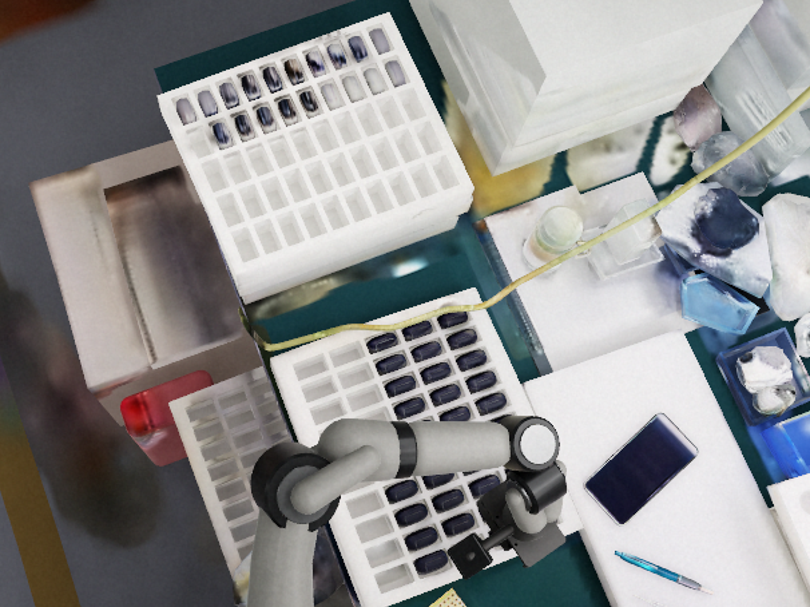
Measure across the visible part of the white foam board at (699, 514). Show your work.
Physical span ≈ 26.1 cm
Edges: (592, 561), (759, 488)
Span in the image = √((759 - 592)² + (561 - 488)²) = 182 px
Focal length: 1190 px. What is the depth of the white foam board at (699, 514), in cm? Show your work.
Distance from the camera = focal length × physical span / span in the image = 1190 × 26.1 / 182 = 170.7 cm
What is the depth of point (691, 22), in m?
1.511
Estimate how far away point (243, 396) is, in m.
2.052
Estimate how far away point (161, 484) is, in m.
2.491
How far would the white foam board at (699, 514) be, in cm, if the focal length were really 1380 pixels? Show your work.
Distance from the camera = focal length × physical span / span in the image = 1380 × 26.1 / 182 = 197.9 cm
